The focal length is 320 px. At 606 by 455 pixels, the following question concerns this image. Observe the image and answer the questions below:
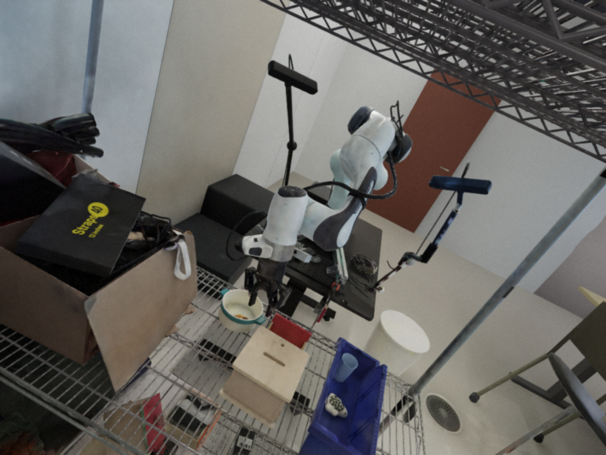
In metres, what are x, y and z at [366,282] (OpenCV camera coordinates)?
(0.281, 0.242, 1.405)

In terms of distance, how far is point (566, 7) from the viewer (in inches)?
9.20

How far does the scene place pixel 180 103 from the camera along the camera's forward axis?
1.561 metres

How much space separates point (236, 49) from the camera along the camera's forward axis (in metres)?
1.793

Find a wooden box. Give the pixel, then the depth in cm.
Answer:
[253, 375], 69.4 cm

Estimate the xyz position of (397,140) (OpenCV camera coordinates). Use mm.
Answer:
(286, -261, 956)

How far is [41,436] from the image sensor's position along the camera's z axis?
82.5cm

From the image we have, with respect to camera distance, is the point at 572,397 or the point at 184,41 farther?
the point at 572,397

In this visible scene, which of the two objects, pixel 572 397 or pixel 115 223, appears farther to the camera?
pixel 572 397

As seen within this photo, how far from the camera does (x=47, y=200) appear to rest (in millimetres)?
774

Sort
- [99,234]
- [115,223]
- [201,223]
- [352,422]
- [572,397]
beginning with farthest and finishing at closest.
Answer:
[201,223], [572,397], [352,422], [115,223], [99,234]

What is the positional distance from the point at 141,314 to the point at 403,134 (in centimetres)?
87.0

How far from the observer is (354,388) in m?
0.917

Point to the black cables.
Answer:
[144,255]

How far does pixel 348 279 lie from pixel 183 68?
1.210 m

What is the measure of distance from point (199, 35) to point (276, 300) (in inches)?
50.75

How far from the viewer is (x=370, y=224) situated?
2.081 meters

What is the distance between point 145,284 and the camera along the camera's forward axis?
717mm

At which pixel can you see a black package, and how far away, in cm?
(82, 229), 64.6 cm

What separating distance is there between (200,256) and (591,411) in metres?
2.163
